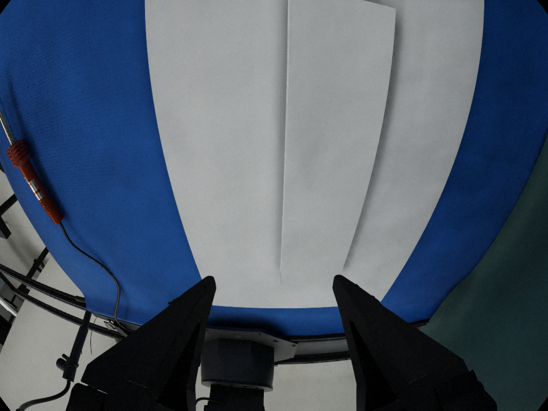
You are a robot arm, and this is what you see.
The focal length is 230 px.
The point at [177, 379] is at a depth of 0.07 metres.
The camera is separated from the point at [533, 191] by 0.16 metres.
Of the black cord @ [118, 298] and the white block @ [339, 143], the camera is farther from the black cord.
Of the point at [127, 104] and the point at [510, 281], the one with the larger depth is the point at [510, 281].
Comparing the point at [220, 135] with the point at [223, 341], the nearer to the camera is the point at [220, 135].
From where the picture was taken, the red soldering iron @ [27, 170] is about 0.14 metres away.
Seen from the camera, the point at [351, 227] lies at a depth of 0.16 metres.
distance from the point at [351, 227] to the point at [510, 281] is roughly 0.30 metres
